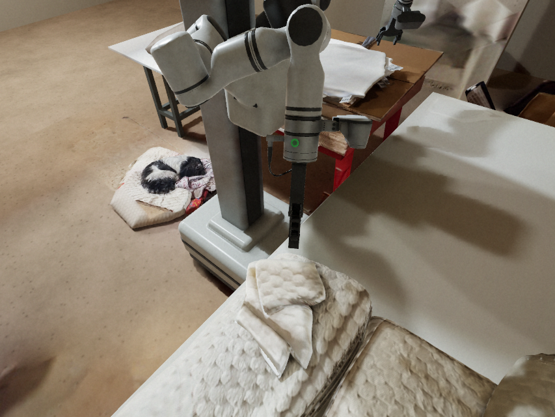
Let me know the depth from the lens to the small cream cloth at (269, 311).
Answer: about 536 mm
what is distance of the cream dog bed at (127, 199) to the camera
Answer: about 2011 mm
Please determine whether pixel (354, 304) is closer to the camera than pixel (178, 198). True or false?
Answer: true
